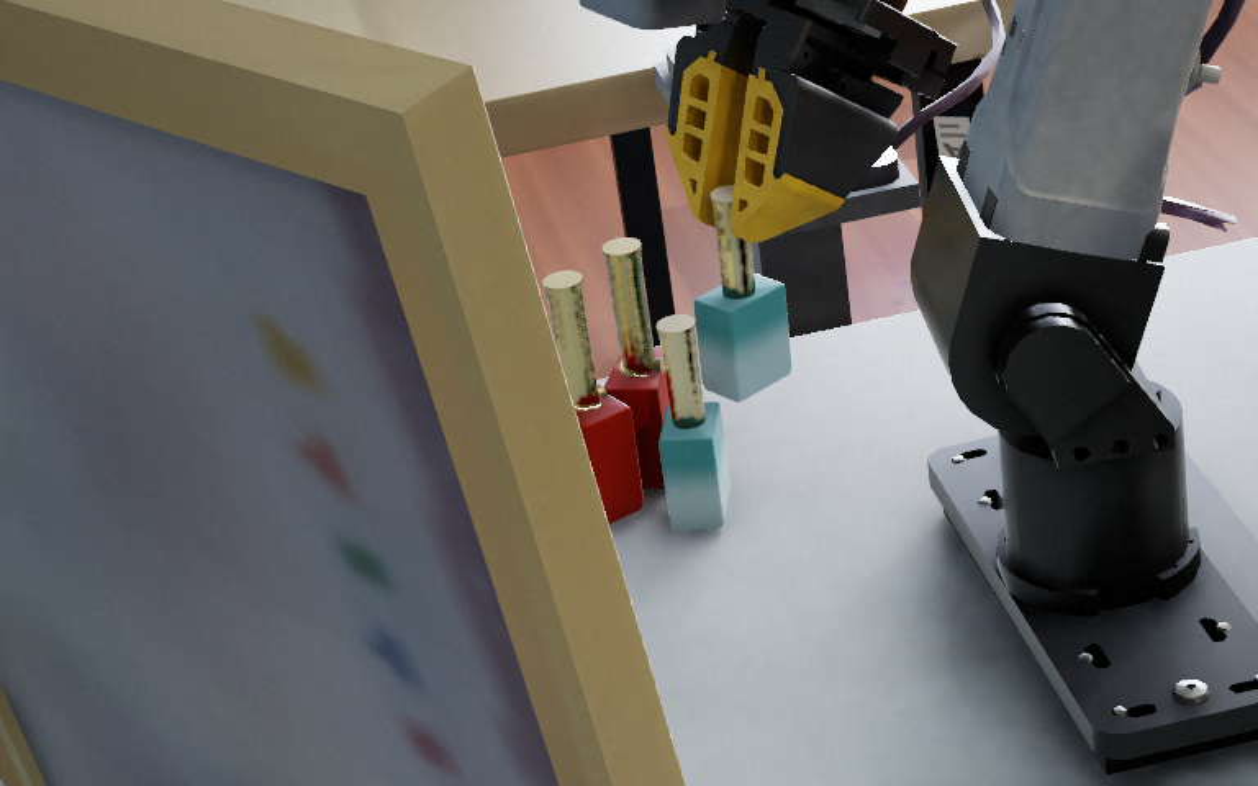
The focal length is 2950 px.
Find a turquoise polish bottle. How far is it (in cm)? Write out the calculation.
Location: (733, 346)
Endpoints: (697, 343), (789, 333)
Apparent span = √((789 - 697)² + (343 - 333)²) = 93 px
True span ≈ 3.6 cm
Depth = focal length · true span / apparent span = 2950 · 3.6 / 93 = 114.2 cm
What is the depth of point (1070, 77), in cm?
91.4
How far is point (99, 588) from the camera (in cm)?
74.0
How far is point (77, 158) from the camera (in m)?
0.614
